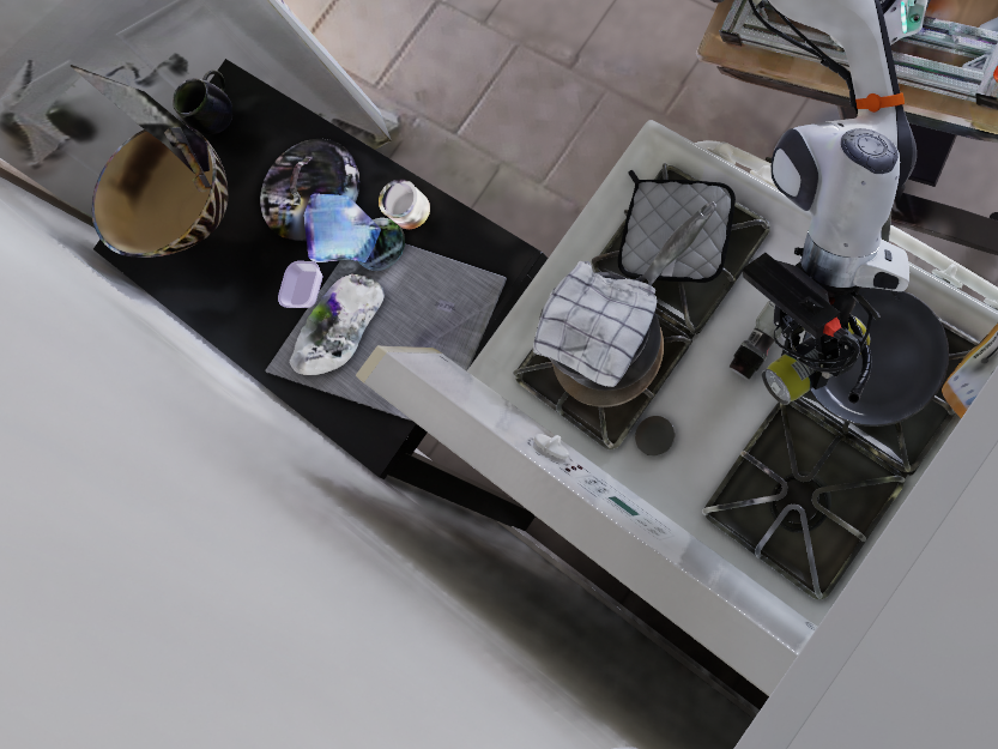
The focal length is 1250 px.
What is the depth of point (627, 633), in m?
2.52
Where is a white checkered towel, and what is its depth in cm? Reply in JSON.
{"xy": [618, 319], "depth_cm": 181.7}
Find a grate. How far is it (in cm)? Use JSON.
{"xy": [869, 447], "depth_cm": 180.4}
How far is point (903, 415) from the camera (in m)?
1.75
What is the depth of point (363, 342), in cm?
234.3
